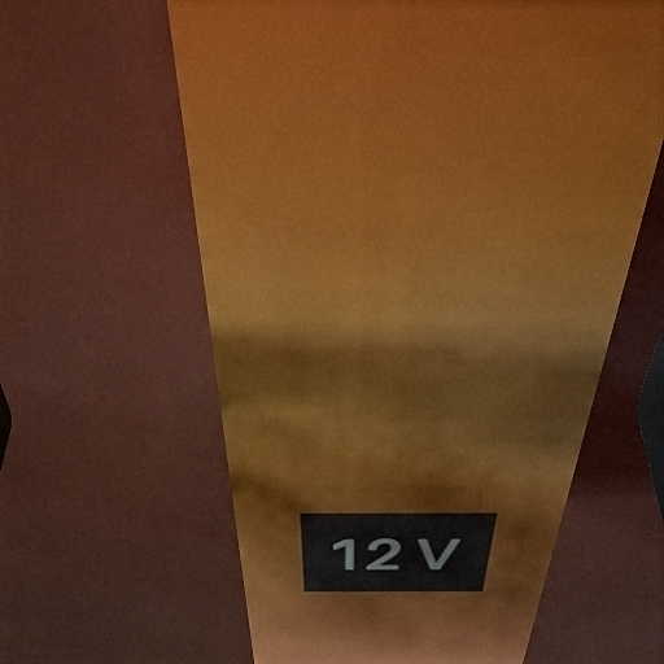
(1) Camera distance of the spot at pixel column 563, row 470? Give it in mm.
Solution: 107mm
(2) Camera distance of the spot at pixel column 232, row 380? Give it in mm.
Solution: 97mm
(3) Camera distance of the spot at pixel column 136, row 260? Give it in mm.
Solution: 208mm
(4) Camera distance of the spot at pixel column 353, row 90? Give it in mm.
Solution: 74mm
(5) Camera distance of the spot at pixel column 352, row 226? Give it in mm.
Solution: 83mm
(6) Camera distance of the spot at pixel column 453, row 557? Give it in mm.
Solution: 119mm
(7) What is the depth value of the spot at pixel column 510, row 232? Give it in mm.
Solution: 84mm
